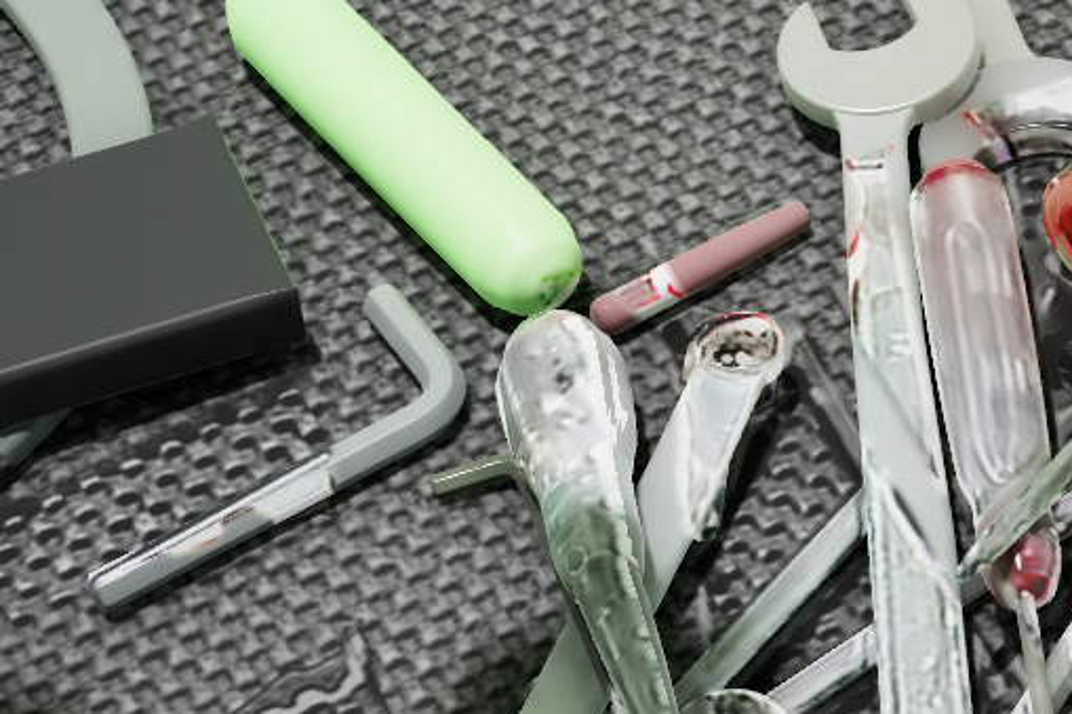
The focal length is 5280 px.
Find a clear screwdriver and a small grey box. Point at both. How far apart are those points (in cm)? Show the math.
Clear screwdriver: pixel (986, 462), depth ≈ 74.1 cm
Small grey box: pixel (91, 283), depth ≈ 78.7 cm
Difference in the image plane ≈ 13.4 cm
Depth difference = 78.7 − 74.1 = 4.6 cm
Straight-line distance = √(difference in the image plane² + depth difference²) = √(13.4² + 4.6²) = 14.2 cm
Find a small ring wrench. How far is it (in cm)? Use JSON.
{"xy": [702, 403], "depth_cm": 76.4}
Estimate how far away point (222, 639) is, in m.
0.754
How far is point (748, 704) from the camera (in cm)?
72.1
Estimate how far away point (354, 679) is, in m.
0.746
